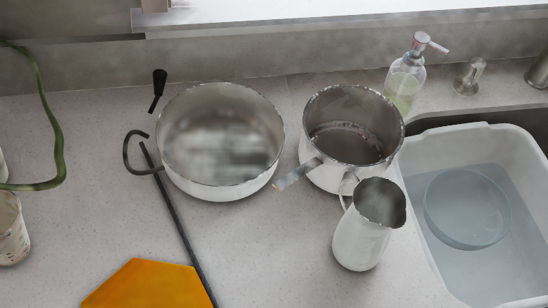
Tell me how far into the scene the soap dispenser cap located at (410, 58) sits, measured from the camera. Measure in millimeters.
1002
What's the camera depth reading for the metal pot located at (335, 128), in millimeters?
1092
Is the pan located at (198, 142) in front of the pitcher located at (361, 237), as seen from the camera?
no
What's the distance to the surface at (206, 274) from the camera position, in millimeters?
915
